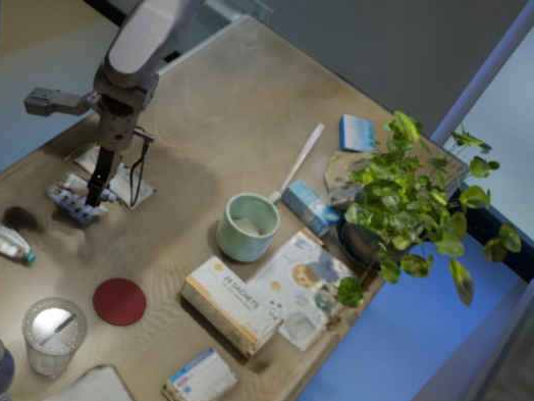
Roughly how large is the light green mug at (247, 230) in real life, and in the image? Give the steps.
Real span ~ 12.3 cm
Opposite edges: (246, 260), (249, 192)
Span in pixels = sqrt((249 - 246)**2 + (260 - 192)**2) = 68 px
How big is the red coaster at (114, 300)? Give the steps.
Real span ~ 8.8 cm
Opposite edges: (95, 290), (143, 313)
Span in pixels = sqrt((143 - 95)**2 + (313 - 290)**2) = 53 px
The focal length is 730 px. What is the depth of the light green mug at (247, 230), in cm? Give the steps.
Depth = focal length * real span / span in pixels = 730 * 12.3 / 68 = 132.0 cm
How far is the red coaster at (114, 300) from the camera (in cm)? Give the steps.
Depth = focal length * real span / span in pixels = 730 * 8.8 / 53 = 121.2 cm
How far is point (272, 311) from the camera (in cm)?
121.1
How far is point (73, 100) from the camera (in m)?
1.124
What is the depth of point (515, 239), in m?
1.252
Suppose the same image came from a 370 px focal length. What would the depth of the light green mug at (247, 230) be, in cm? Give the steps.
Depth = focal length * real span / span in pixels = 370 * 12.3 / 68 = 66.9 cm
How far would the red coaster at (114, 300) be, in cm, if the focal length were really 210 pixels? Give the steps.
Depth = focal length * real span / span in pixels = 210 * 8.8 / 53 = 34.9 cm
